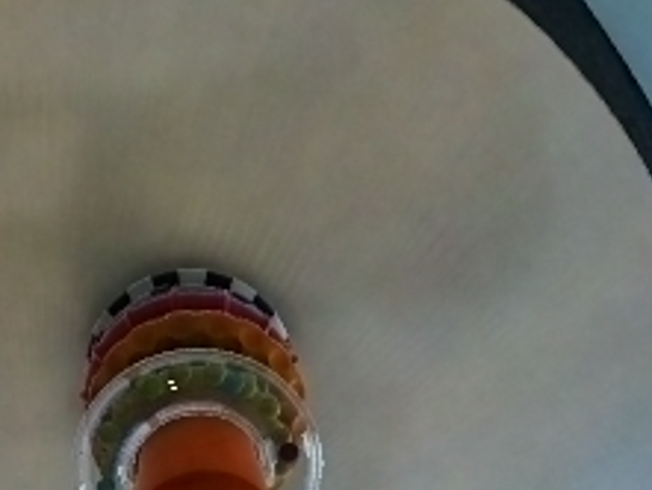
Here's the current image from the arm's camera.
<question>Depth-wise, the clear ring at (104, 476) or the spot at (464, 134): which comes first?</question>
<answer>The nearer one is the clear ring at (104, 476).</answer>
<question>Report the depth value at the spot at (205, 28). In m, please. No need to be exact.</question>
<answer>0.34m, roughly.</answer>
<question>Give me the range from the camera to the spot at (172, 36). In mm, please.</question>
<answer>Its depth is about 336mm.</answer>
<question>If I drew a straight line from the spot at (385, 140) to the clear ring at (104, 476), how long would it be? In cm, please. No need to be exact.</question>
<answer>The distance is about 23cm.</answer>
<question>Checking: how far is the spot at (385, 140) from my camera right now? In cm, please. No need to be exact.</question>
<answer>Roughly 36cm.</answer>
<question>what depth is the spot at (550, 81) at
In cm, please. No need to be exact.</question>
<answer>About 39cm.</answer>
